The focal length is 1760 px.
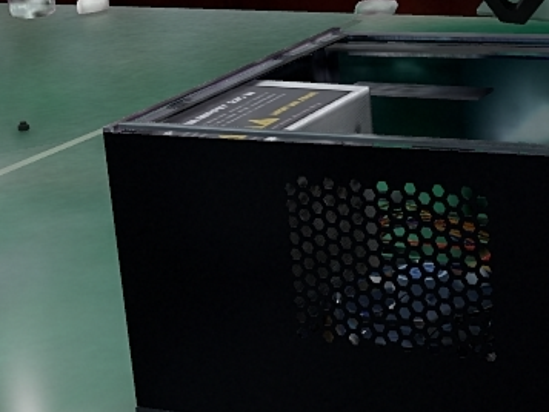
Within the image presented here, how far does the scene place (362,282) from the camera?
3.380 ft

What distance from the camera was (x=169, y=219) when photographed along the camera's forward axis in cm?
93.9

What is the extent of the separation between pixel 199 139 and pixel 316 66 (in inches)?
9.87

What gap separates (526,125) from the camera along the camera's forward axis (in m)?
1.13

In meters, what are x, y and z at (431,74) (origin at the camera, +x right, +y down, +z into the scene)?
(0.101, -0.085, 1.147)

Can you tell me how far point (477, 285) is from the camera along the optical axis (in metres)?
0.86

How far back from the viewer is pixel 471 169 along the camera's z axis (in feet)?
2.77

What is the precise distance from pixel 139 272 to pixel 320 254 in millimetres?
103

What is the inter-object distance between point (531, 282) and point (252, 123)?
192mm

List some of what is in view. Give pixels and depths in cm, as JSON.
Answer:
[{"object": "open computer case", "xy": [236, 166], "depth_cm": 90.8}]

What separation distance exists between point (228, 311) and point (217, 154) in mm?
88

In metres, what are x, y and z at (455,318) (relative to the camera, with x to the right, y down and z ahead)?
(0.094, 0.059, 0.918)

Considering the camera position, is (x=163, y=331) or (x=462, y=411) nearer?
(x=462, y=411)

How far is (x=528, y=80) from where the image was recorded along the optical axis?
111.7 centimetres

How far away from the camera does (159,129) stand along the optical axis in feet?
3.04

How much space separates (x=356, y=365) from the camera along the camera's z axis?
2.986 feet
